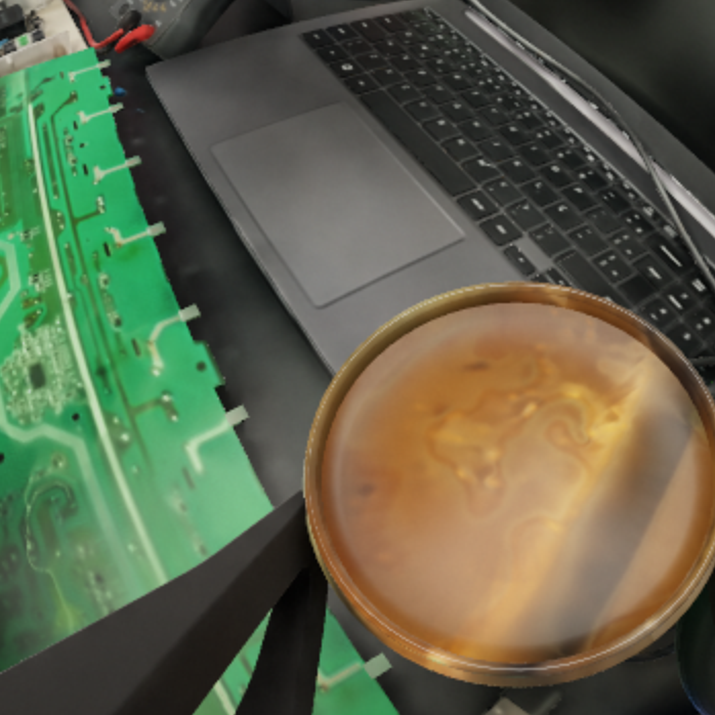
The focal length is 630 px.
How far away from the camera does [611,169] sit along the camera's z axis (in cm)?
32.9

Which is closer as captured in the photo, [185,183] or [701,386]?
[701,386]

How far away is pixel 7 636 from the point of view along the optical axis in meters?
0.174

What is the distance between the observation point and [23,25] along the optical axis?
14.65 inches

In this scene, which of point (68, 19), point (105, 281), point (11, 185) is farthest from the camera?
point (68, 19)

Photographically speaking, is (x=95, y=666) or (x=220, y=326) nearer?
(x=95, y=666)

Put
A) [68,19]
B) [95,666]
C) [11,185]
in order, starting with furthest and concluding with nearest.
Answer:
[68,19], [11,185], [95,666]

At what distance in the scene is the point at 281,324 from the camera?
0.276 metres

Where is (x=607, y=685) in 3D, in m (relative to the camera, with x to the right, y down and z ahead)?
(0.087, 0.125, 0.200)

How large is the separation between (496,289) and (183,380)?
14.5 cm

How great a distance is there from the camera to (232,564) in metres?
0.081

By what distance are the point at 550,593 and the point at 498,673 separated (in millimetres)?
16

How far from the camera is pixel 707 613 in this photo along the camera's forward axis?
4.92 inches

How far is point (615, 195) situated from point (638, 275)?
5.7 cm

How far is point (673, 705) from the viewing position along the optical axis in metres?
0.195

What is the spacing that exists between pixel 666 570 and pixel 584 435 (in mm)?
27

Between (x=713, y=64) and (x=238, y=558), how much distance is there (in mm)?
357

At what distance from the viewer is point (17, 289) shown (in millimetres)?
242

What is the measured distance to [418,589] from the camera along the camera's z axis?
0.309 ft

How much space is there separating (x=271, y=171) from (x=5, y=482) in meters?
0.192

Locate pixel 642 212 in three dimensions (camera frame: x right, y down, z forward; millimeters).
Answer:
(154, -81, 313)

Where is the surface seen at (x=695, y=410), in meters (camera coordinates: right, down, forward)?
(0.058, 0.010, 0.098)
